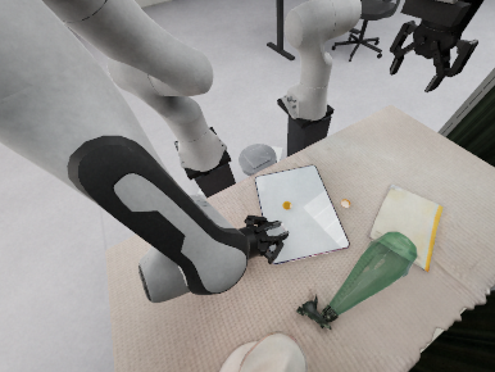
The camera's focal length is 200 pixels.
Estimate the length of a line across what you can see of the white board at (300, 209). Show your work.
Actual size ≈ 29.5 cm
Opposite edges: (291, 169), (312, 256)
Apparent size = √((312 − 291)² + (256 − 169)²) = 89 px
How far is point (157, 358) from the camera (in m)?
0.45
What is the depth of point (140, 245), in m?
0.60
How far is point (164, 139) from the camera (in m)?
1.91
